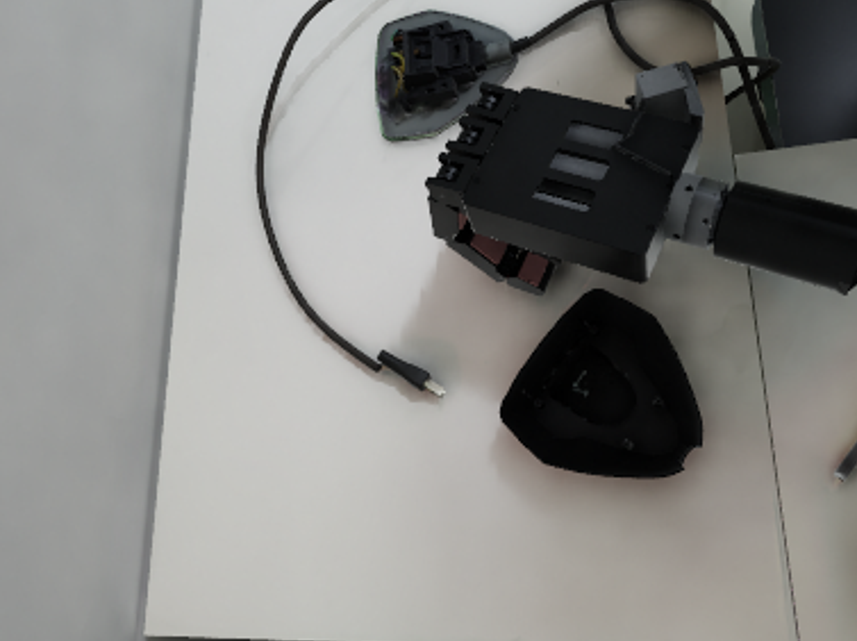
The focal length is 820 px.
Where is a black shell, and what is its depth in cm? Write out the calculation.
Position in the image: (635, 430)
Edges: (540, 343), (684, 458)
Apparent span = sqrt((684 - 540)**2 + (458 - 343)**2) = 184 px
Actual span ~ 13.3 cm
Depth = focal length * actual span / apparent span = 820 * 13.3 / 184 = 59.3 cm
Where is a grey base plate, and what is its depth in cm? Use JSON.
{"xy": [414, 48], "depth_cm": 74.6}
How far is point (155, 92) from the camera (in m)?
0.80
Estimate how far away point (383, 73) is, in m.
0.78
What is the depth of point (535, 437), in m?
0.61
